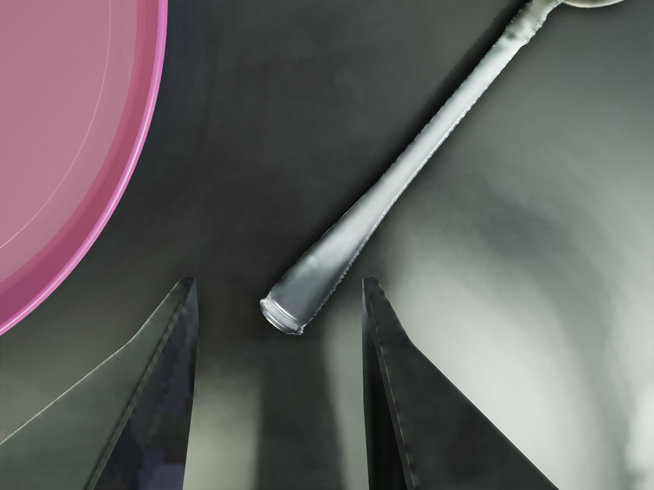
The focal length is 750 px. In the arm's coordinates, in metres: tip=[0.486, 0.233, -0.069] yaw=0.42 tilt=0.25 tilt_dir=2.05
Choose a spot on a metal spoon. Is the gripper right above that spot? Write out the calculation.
Metal spoon: at (289, 295)
Where the gripper would land: (286, 279)
Gap right in the image ≈ 0.001 m
Gap up in the image ≈ -0.005 m
Image right, in the arm's axes = (cos(yaw), sin(yaw)) = (cos(0.42), sin(0.42)) = (0.913, 0.408)
Image up, in the arm's axes = (-sin(yaw), cos(yaw)) = (-0.408, 0.913)
Move = gap right · image right + gap up · image up = 0.001 · (0.913, 0.408) + (-0.005) · (-0.408, 0.913) = (0.003, -0.004) m
Target = tip + move = (0.486, 0.233) + (0.003, -0.004) = (0.489, 0.229) m
Distance to move = √(0.003² + (-0.004)²) = 0.005 m
Lined up (within 0.02 m)? 0.005 < 0.02, so yes
